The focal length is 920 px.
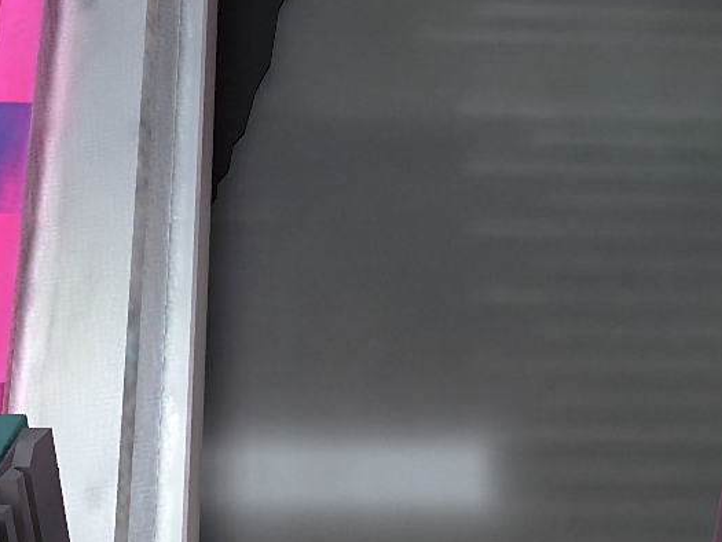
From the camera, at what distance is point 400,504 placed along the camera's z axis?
0.24m

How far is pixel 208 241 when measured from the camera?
0.26 m

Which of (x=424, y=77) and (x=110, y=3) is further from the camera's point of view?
(x=424, y=77)

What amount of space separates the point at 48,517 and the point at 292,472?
0.454 ft

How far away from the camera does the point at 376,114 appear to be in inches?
10.90

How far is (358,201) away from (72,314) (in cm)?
8.8

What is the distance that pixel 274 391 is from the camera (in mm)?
249

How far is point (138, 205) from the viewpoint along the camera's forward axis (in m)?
0.23

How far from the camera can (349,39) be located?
0.933 feet

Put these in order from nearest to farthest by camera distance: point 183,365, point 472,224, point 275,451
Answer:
point 183,365 < point 275,451 < point 472,224

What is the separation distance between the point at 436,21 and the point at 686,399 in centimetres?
13.5

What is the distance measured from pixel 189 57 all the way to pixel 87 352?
0.271 feet

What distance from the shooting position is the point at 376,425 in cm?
24.8

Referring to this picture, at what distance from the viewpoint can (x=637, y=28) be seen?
0.957ft

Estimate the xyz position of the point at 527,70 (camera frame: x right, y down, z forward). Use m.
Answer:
(0.051, -0.061, 0.285)

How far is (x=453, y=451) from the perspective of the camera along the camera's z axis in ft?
0.81

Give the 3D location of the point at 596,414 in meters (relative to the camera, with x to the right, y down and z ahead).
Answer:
(0.065, 0.039, 0.252)

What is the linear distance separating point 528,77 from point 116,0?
122mm

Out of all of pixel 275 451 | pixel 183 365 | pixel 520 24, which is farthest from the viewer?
pixel 520 24

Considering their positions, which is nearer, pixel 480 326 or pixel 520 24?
pixel 480 326

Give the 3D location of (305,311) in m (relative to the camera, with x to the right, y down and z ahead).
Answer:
(-0.015, 0.011, 0.257)

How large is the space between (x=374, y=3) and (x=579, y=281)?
0.11 meters
